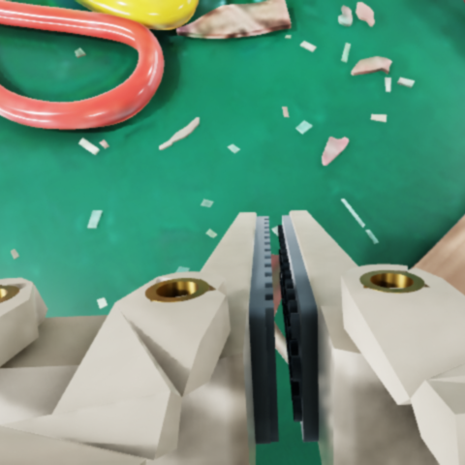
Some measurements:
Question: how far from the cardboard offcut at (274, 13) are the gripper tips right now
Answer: 0.128 metres

